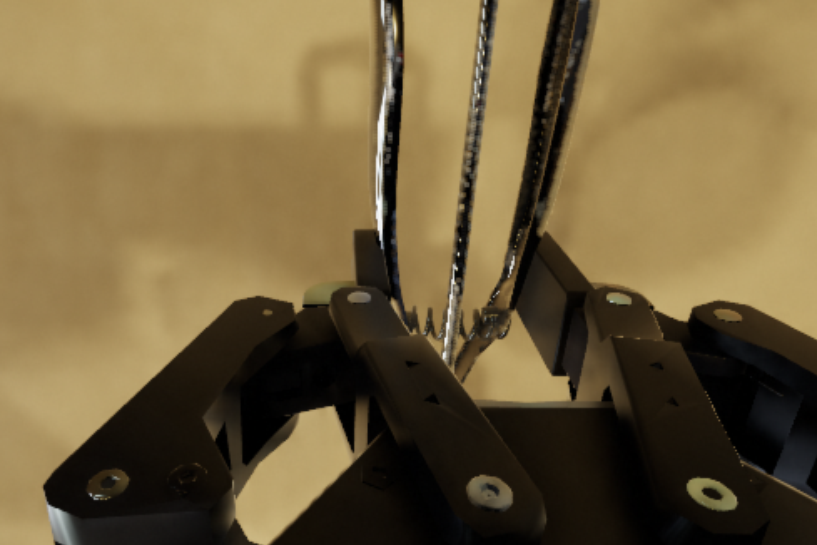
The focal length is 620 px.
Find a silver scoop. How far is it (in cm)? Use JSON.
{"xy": [553, 91], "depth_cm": 14.5}
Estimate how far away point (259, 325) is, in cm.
11.5
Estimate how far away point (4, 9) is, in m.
0.23
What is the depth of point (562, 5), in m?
0.14
